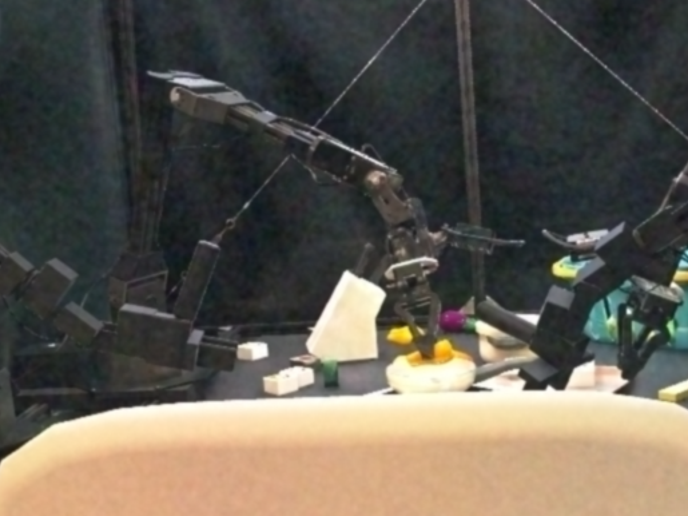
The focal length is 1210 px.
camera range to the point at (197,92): 1.60 m
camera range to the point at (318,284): 2.15 m
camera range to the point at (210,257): 1.22 m
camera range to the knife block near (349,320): 1.87 m
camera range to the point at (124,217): 2.14 m
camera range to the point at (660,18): 2.01 m
